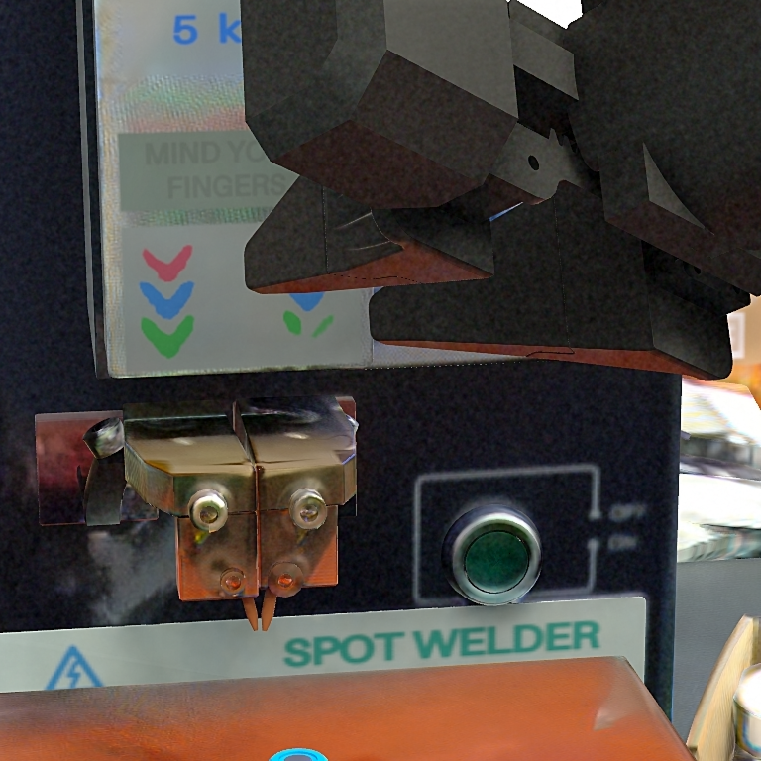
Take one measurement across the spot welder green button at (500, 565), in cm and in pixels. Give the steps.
Real size ≈ 2.1 cm
Opposite edges: (474, 539), (517, 582)
Size in the image = √((517 − 474)² + (582 − 539)²) = 61 px
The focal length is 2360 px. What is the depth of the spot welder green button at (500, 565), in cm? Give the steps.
Distance = focal length × real size / size in the image = 2360 × 2.1 / 61 = 81.2 cm
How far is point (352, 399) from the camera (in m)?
0.746
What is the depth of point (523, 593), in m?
0.768
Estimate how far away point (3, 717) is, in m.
0.699
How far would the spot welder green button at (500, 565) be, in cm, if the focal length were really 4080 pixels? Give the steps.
Distance = focal length × real size / size in the image = 4080 × 2.1 / 61 = 140.5 cm
